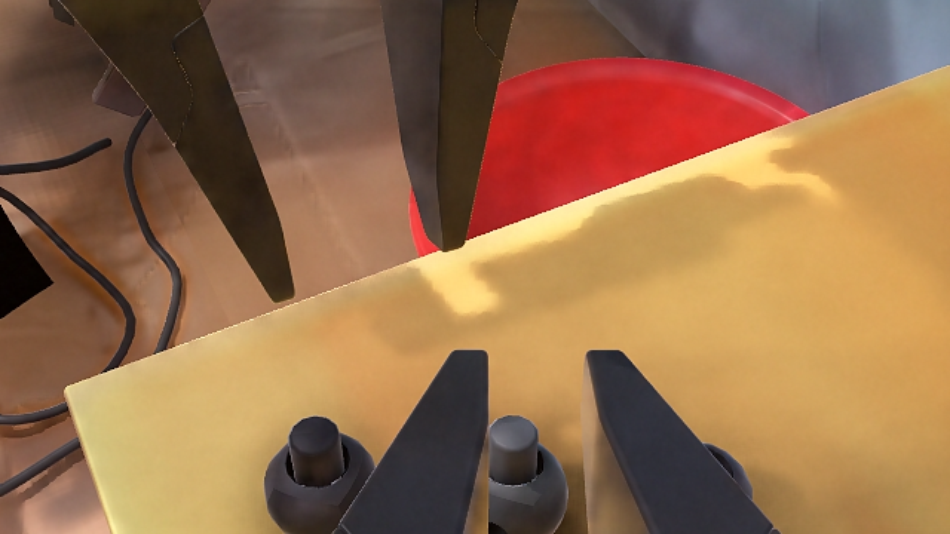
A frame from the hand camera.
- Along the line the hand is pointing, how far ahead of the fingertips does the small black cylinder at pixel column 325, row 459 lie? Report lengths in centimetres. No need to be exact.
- 2 cm
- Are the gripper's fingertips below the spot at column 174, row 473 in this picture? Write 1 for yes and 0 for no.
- 0
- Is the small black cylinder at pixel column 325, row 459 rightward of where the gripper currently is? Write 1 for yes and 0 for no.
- 0
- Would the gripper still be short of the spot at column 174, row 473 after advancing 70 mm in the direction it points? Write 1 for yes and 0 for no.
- 0
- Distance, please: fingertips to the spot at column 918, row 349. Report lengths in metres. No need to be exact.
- 0.11 m
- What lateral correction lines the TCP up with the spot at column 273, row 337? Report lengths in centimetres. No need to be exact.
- left: 4 cm
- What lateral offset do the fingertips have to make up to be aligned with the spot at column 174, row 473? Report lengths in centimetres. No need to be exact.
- left: 6 cm
